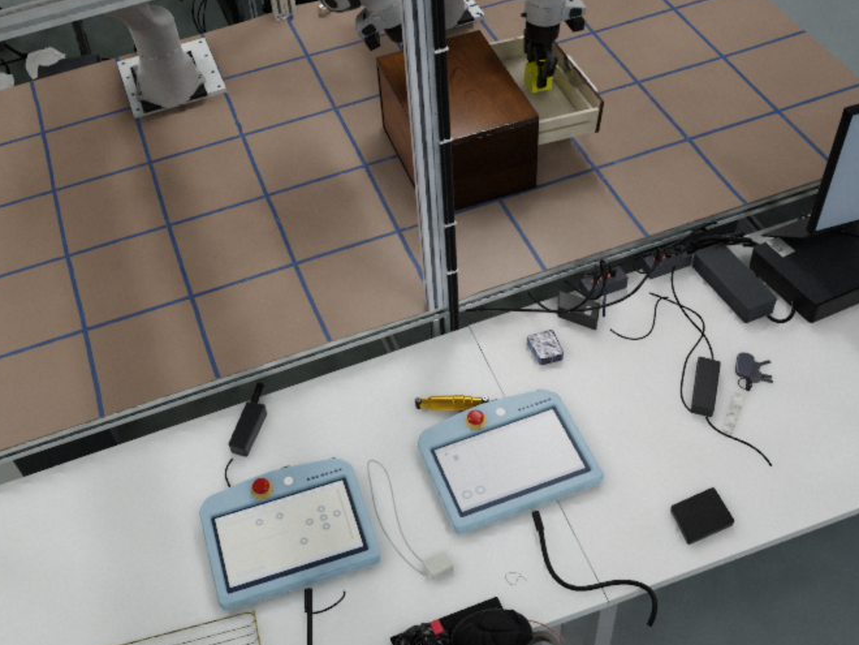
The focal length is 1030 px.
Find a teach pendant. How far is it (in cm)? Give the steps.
Position in the image: (478, 473)
Edges: (432, 483), (579, 430)
Apparent span = √((579 − 432)² + (483 − 430)²) = 156 px
Actual span ≈ 30.1 cm
Distance = focal length × actual span / apparent span = 1030 × 30.1 / 156 = 198.7 cm
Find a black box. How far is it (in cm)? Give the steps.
Position in the image: (708, 507)
Edges: (678, 526), (724, 505)
Apparent span = √((724 − 678)² + (526 − 505)²) = 51 px
Actual span ≈ 9.5 cm
Distance = focal length × actual span / apparent span = 1030 × 9.5 / 51 = 191.9 cm
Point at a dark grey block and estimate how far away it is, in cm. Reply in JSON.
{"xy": [750, 291], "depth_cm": 213.7}
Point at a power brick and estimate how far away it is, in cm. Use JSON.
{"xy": [247, 426], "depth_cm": 204.9}
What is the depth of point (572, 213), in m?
2.291
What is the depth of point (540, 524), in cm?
185.6
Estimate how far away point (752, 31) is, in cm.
266.4
